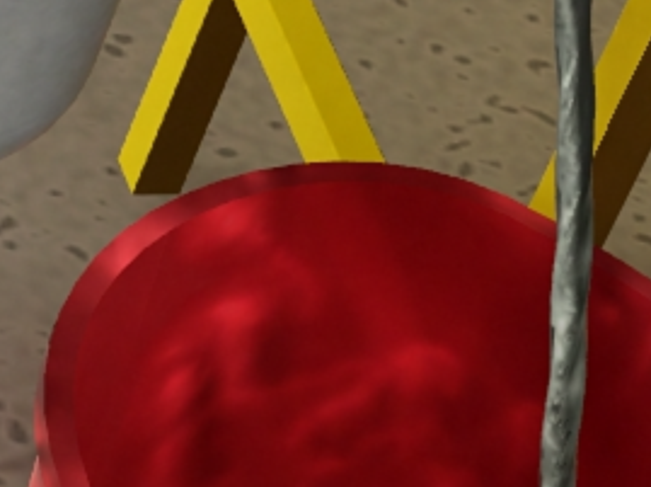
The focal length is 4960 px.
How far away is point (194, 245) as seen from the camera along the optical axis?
190.1cm

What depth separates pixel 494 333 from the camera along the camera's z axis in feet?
6.490

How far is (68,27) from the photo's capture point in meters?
1.064

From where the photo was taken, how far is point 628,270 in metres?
1.951

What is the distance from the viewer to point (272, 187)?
75.25 inches

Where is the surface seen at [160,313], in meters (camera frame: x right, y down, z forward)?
(-0.063, 0.027, 1.915)

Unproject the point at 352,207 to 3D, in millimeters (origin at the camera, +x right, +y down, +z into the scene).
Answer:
(10, -14, 1938)

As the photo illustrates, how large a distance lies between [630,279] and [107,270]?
0.732 feet

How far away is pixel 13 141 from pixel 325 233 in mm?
860

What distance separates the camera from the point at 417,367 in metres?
1.994

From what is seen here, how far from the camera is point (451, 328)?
1.981m

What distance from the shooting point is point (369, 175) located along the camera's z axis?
193.4cm

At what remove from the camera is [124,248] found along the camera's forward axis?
1.862 meters

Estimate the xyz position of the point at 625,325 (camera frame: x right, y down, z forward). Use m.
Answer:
(0.118, 0.032, 1.953)
